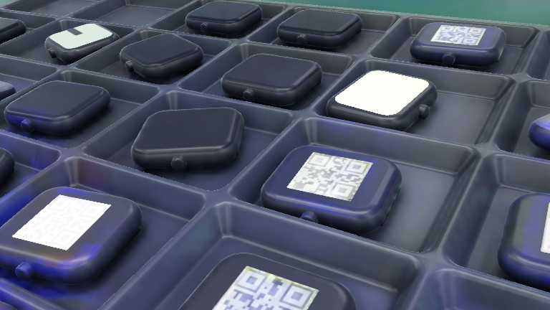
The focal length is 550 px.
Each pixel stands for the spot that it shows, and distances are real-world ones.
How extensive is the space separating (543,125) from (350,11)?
168mm

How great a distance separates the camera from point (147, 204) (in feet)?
0.67

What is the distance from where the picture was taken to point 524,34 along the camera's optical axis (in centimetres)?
28.7

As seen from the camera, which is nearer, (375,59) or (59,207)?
(59,207)

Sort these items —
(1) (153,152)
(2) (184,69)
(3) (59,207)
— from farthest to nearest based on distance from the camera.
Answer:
(2) (184,69), (1) (153,152), (3) (59,207)

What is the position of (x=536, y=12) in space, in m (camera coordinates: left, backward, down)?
(-0.168, -0.354, -0.091)

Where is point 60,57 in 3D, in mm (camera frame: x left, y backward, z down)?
(127, -325, -57)

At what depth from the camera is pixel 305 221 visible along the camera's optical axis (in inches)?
6.84

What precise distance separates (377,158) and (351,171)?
0.01 metres

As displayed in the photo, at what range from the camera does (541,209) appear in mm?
165

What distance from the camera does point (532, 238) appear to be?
0.508 feet

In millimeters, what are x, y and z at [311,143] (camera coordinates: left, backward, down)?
(-15, -228, -5)

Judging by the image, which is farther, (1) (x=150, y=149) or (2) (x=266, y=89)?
(2) (x=266, y=89)

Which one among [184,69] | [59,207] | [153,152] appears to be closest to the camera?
[59,207]

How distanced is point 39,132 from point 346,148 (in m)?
0.15

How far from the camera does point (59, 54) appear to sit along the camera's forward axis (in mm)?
325

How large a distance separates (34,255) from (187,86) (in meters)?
0.13

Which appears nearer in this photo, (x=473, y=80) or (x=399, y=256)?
(x=399, y=256)

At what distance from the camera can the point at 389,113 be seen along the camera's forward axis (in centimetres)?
22.1

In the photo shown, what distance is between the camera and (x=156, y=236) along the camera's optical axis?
189 mm

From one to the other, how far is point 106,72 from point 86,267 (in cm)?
17.4

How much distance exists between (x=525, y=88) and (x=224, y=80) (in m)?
0.14

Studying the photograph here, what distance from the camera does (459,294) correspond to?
0.15 m
